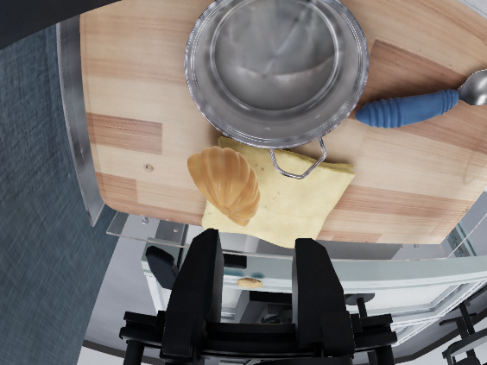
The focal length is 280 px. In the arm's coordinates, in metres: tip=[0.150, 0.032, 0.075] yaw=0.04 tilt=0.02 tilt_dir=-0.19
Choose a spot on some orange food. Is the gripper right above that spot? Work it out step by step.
Orange food: at (231, 184)
Spot straight below the gripper: (257, 132)
Gap right in the picture ≈ -0.015 m
Gap up in the picture ≈ -0.006 m
Picture right, in the arm's axes = (cos(yaw), sin(yaw)) = (cos(0.04), sin(0.04)) = (0.999, 0.040)
Picture up, in the arm's axes = (-sin(yaw), cos(yaw)) = (-0.040, 0.999)
Move = gap right · picture right + gap up · picture up = -0.015 · (0.999, 0.040) + (-0.006) · (-0.040, 0.999) = (-0.015, -0.007) m
Target = tip + move = (0.150, 0.032) + (-0.015, -0.007) = (0.135, 0.025) m
Distance to move = √((-0.015)² + (-0.007)²) = 0.017 m
Lined up (within 0.02 m)? 0.017 < 0.02, so yes
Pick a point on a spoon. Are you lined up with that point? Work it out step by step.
Spoon: at (474, 86)
Spot straight below the gripper: (257, 132)
Gap right in the picture ≈ 0.169 m
Gap up in the picture ≈ 0.045 m
Picture right, in the arm's axes = (cos(yaw), sin(yaw)) = (cos(0.04), sin(0.04)) = (0.999, 0.040)
Picture up, in the arm's axes = (-sin(yaw), cos(yaw)) = (-0.040, 0.999)
Move = gap right · picture right + gap up · picture up = 0.169 · (0.999, 0.040) + 0.045 · (-0.040, 0.999) = (0.167, 0.052) m
Target = tip + move = (0.150, 0.032) + (0.167, 0.052) = (0.317, 0.084) m
Distance to move = √(0.167² + 0.052²) = 0.175 m
Lined up (within 0.02 m)? 0.175 ≥ 0.02, so no
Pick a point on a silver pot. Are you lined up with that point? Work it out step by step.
Silver pot: at (274, 60)
Spot straight below the gripper: (257, 132)
Gap right in the picture ≈ 0.010 m
Gap up in the picture ≈ 0.053 m
Picture right, in the arm's axes = (cos(yaw), sin(yaw)) = (cos(0.04), sin(0.04)) = (0.999, 0.040)
Picture up, in the arm's axes = (-sin(yaw), cos(yaw)) = (-0.040, 0.999)
Move = gap right · picture right + gap up · picture up = 0.010 · (0.999, 0.040) + 0.053 · (-0.040, 0.999) = (0.008, 0.053) m
Target = tip + move = (0.150, 0.032) + (0.008, 0.053) = (0.158, 0.085) m
Distance to move = √(0.008² + 0.053²) = 0.054 m
Lined up (within 0.02 m)? 0.054 ≥ 0.02, so no
